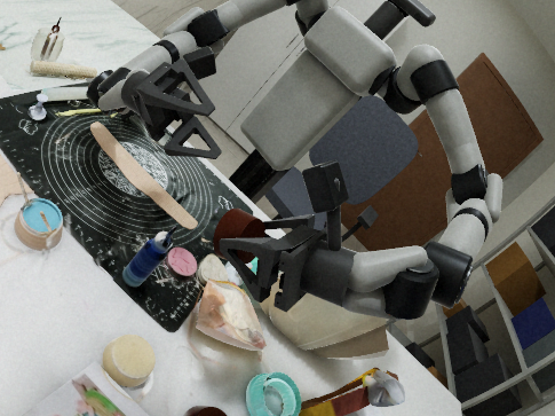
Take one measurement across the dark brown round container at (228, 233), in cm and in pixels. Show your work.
Real size ≈ 5.7 cm
Edges: (212, 243), (256, 217)
Size in the image = √((256 - 212)² + (243 - 217)²) = 51 px
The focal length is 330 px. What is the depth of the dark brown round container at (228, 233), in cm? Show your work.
Distance = focal length × real size / size in the image = 330 × 5.7 / 51 = 36.9 cm
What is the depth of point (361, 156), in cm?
169.7
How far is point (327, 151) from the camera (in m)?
1.775
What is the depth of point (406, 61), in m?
0.541
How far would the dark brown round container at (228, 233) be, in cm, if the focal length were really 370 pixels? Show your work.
Distance = focal length × real size / size in the image = 370 × 5.7 / 51 = 41.4 cm
